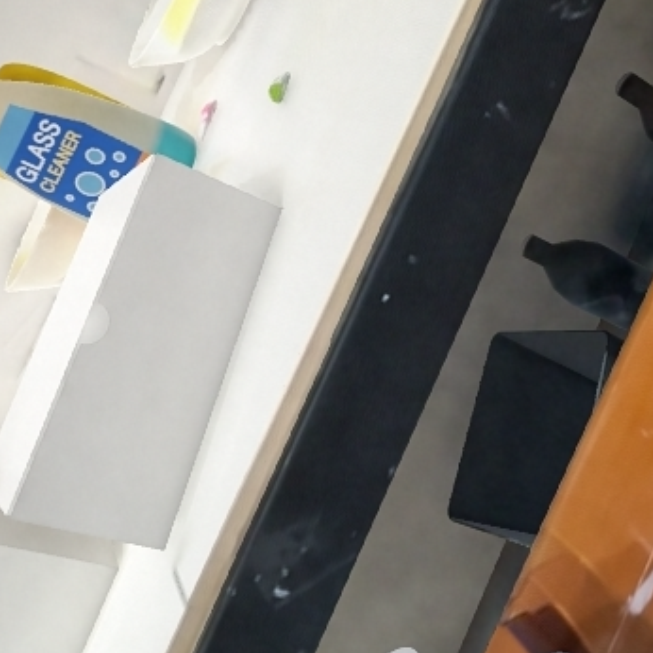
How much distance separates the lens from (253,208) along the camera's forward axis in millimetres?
396

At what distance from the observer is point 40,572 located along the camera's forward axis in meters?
0.41

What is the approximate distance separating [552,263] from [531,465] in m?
0.24

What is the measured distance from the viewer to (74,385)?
36.0cm

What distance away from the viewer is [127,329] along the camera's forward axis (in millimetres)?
369

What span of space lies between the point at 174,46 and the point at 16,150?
150mm

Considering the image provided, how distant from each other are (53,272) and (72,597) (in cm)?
37.1

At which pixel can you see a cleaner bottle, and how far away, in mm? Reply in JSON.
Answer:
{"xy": [51, 133], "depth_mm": 579}

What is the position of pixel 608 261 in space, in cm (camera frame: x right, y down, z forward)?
(31.5, -7.3, 88.2)

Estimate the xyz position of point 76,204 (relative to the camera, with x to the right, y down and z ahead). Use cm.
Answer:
(-17.5, -9.0, 61.1)

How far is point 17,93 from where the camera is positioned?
573 millimetres

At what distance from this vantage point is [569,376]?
983mm

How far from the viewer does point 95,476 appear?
1.194ft

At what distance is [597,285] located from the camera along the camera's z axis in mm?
880
